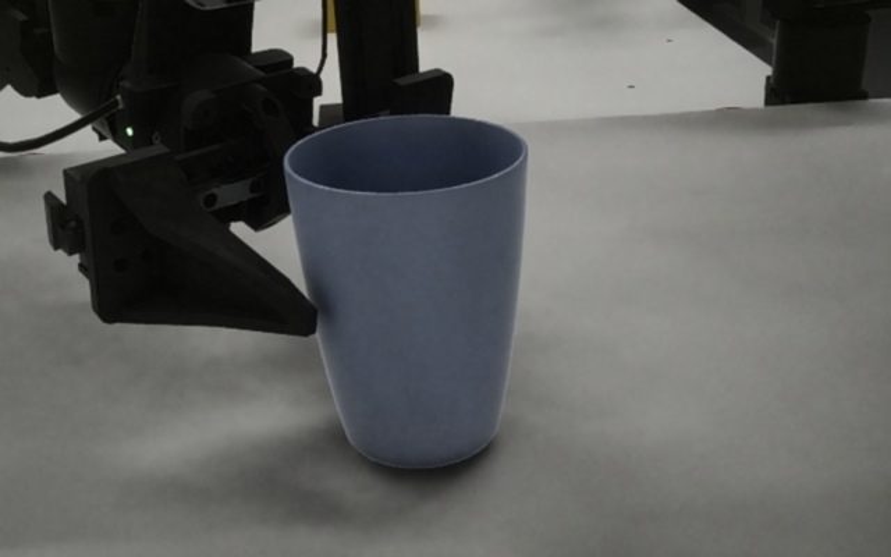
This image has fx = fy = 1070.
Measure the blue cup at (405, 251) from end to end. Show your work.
True span ≈ 12.1 cm
Edge pixels: (405, 115), (405, 467)
Apparent span = 467 - 115 = 352 px
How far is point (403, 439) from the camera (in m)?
0.353
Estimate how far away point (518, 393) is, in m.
0.406
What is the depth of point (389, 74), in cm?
80.2
